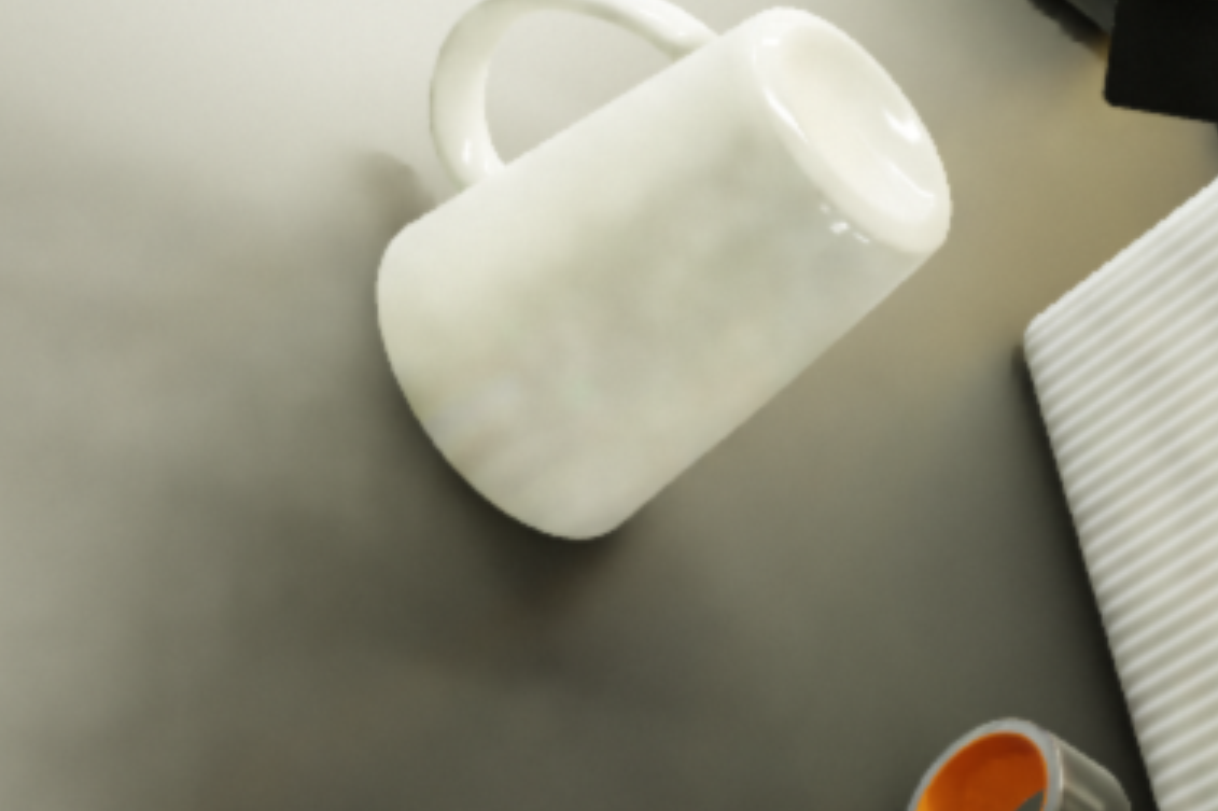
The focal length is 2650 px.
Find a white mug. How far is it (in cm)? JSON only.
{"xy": [718, 198], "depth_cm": 52.8}
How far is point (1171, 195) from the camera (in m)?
0.91
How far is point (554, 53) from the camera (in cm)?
69.1
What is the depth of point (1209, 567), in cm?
68.2
